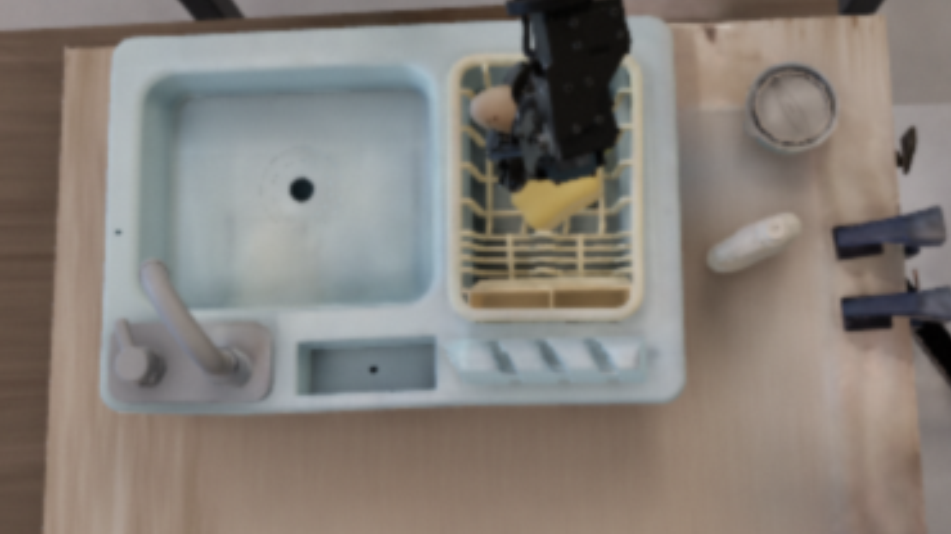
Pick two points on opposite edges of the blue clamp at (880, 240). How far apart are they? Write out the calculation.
Physical size: about 7.6 cm
Edges: (835, 250), (945, 227)
Size in the image = sqrt((945 - 835)^2 + (250 - 227)^2) = 112 px
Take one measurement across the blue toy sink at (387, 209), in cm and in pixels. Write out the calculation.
Physical size: about 26.4 cm
Edges: (382, 25), (394, 407)
Size in the image = sqrt((394 - 382)^2 + (407 - 25)^2) = 382 px
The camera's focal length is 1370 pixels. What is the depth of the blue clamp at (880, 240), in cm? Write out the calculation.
Distance from the camera = focal length * physical size / size in the image = 1370 * 7.6 / 112 = 93.0 cm
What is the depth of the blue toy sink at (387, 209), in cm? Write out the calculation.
Distance from the camera = focal length * physical size / size in the image = 1370 * 26.4 / 382 = 94.7 cm
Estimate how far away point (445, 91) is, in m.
0.947
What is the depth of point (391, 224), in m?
0.987
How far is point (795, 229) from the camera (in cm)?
91.3
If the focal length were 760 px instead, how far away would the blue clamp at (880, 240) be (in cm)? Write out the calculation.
Distance from the camera = focal length * physical size / size in the image = 760 * 7.6 / 112 = 51.6 cm
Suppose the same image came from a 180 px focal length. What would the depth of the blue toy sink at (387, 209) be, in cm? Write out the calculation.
Distance from the camera = focal length * physical size / size in the image = 180 * 26.4 / 382 = 12.4 cm
